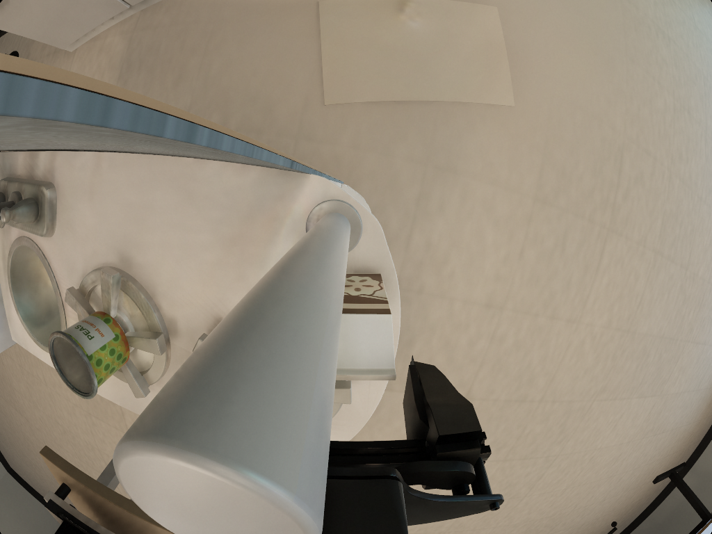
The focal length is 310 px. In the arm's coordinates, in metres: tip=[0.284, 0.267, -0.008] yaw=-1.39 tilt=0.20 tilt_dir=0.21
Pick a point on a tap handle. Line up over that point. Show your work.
Tap handle: at (26, 213)
Going straight down, the gripper lands at: (346, 365)
Offset right in the picture ~ -0.335 m
Offset up in the picture ~ 0.086 m
Picture right, in the arm's axes = (cos(yaw), sin(yaw)) = (cos(-1.39), sin(-1.39)) = (0.180, -0.984)
Picture up, in the arm's axes = (-sin(yaw), cos(yaw)) = (0.984, 0.180)
Move = offset right * picture right + offset up * picture up = -0.335 * (0.180, -0.984) + 0.086 * (0.984, 0.180) = (0.024, 0.345) m
Goal = tip + move = (0.284, 0.267) + (0.024, 0.345) = (0.308, 0.612) m
Distance to move = sqrt(0.024**2 + 0.345**2) = 0.346 m
Lined up already (within 0.02 m)? 0.346 >= 0.02, so no
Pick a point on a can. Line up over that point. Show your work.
Can: at (101, 348)
Going straight down, the gripper lands at: (346, 365)
Offset right in the picture ~ -0.209 m
Offset up in the picture ~ -0.036 m (as if seen from straight overhead; perspective puts the point's pixel above the landing spot)
Picture right, in the arm's axes = (cos(yaw), sin(yaw)) = (cos(-1.39), sin(-1.39)) = (0.180, -0.984)
Picture up, in the arm's axes = (-sin(yaw), cos(yaw)) = (0.984, 0.180)
Move = offset right * picture right + offset up * picture up = -0.209 * (0.180, -0.984) + (-0.036) * (0.984, 0.180) = (-0.073, 0.199) m
Goal = tip + move = (0.284, 0.267) + (-0.073, 0.199) = (0.211, 0.466) m
Distance to move = sqrt((-0.073)**2 + 0.199**2) = 0.212 m
Lined up already (within 0.02 m)? 0.212 >= 0.02, so no
